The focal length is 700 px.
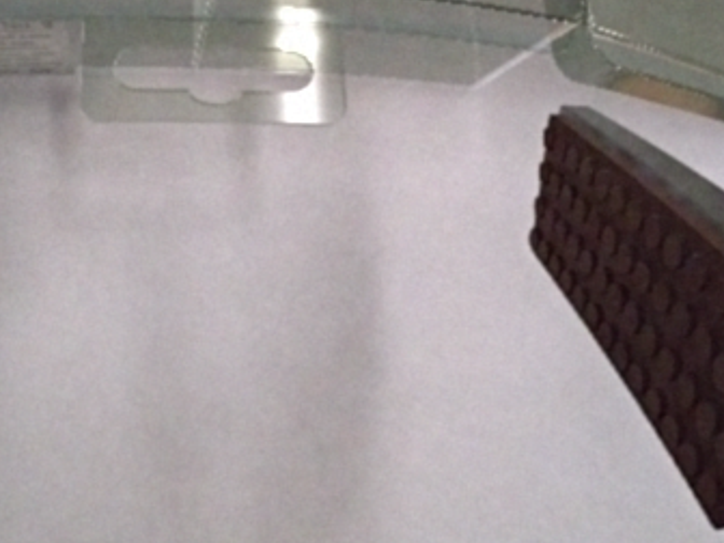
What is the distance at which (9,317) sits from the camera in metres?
0.119

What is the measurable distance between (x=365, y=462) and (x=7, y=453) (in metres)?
0.071

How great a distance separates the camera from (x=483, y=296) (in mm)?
150

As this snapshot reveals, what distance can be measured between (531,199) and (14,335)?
0.113 meters

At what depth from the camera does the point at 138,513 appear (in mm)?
124

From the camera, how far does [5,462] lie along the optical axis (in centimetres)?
11.7

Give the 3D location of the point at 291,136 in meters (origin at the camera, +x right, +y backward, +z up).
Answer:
(-0.014, -0.140, 0.027)

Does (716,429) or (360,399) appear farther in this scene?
(360,399)

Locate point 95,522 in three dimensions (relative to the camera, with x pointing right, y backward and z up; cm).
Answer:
(-5.0, -12.1, -4.8)

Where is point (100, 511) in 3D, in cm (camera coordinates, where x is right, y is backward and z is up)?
(-4.9, -12.2, -4.6)

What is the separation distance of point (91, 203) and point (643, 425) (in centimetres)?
13.6

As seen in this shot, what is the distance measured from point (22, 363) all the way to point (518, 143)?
115 mm

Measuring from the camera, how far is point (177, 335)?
0.424ft

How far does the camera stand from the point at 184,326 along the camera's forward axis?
0.130 m

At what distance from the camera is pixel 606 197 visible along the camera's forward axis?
2.92 inches

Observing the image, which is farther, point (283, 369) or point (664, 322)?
point (283, 369)

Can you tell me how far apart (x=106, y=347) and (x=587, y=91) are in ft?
0.412

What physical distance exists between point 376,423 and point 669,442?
0.279 feet

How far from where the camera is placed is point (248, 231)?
13.5 centimetres

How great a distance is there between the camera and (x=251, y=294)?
0.134 meters
